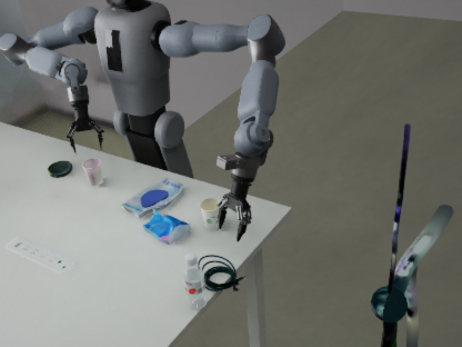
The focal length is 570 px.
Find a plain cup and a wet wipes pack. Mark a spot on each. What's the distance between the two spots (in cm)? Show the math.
Plain cup: pixel (90, 165), depth ≈ 221.0 cm
Wet wipes pack: pixel (164, 190), depth ≈ 208.6 cm
Offset in the image plane ≈ 30.7 cm
Depth offset = 221.0 − 208.6 = 12.4 cm
Total distance = √(offset in the image plane² + depth offset²) = √(30.7² + 12.4²) = 33.1 cm
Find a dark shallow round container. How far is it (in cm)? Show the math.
Pixel: (59, 167)
Edges: (48, 169), (72, 169)
Apparent span = 72 − 48 = 24 px
Actual span ≈ 10.0 cm
Depth = focal length × actual span / apparent span = 570 × 10.0 / 24 = 237.5 cm
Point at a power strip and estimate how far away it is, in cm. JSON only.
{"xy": [56, 266], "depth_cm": 183.8}
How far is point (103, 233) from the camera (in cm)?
195.4
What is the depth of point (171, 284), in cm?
170.9
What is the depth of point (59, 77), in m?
2.125
